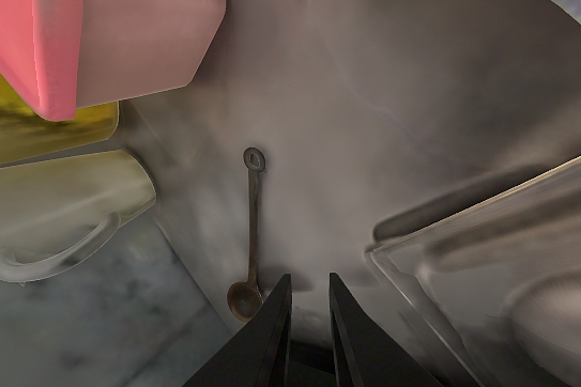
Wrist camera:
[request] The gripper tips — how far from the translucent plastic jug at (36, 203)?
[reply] 258 mm
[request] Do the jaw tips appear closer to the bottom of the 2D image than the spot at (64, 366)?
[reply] no
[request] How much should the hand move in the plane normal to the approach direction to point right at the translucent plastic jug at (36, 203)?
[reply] left by 233 mm; down by 13 mm
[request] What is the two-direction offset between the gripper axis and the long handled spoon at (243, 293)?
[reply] left by 80 mm; down by 140 mm
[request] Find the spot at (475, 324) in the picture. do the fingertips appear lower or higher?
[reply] higher
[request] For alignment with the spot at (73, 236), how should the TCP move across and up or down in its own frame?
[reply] left by 223 mm; down by 49 mm
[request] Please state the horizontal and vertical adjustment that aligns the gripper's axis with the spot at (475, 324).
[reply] right by 94 mm; down by 42 mm
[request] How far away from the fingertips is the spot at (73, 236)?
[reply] 255 mm
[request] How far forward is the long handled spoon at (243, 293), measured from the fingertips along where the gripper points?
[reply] 123 mm
